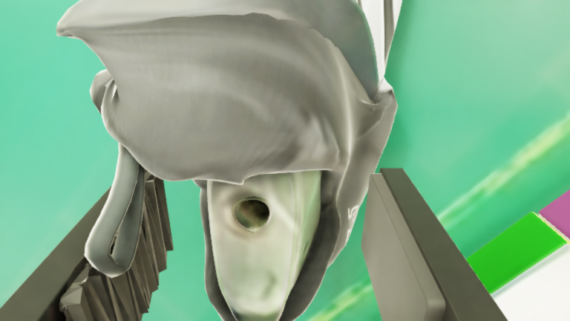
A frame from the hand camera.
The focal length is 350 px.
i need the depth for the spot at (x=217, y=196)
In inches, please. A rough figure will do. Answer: 4 in
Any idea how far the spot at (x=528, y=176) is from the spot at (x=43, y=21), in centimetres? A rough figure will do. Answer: 26 cm
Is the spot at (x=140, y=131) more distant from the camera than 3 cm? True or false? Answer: true
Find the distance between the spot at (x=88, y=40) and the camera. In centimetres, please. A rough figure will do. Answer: 8 cm
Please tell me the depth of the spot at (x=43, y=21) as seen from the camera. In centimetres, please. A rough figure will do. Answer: 19 cm
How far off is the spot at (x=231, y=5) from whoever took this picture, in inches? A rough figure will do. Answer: 3 in
